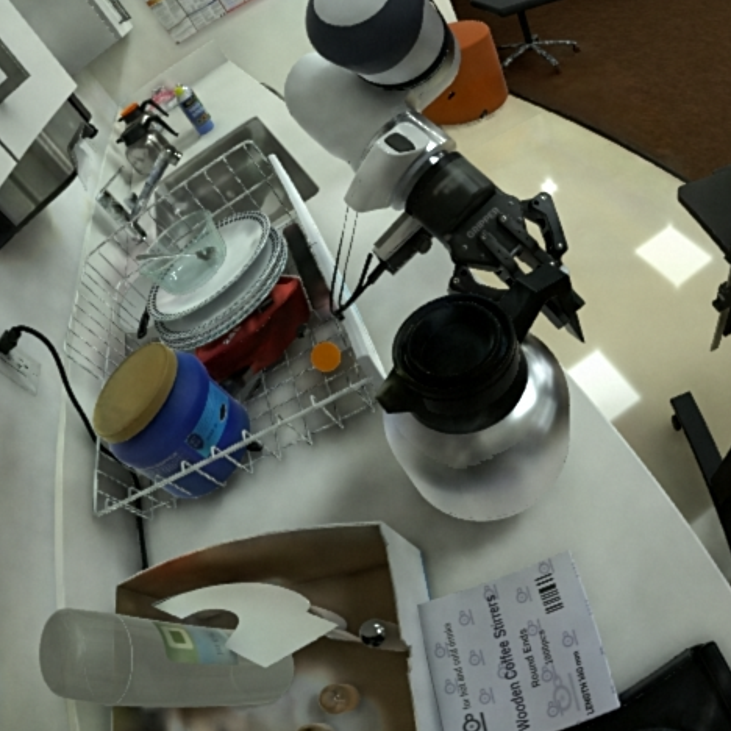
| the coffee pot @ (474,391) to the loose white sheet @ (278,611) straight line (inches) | 10.5 |
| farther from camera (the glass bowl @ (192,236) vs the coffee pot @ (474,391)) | glass bowl |
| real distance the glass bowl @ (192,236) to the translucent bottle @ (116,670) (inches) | 28.6 |
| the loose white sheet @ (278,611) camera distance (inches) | 15.7 |
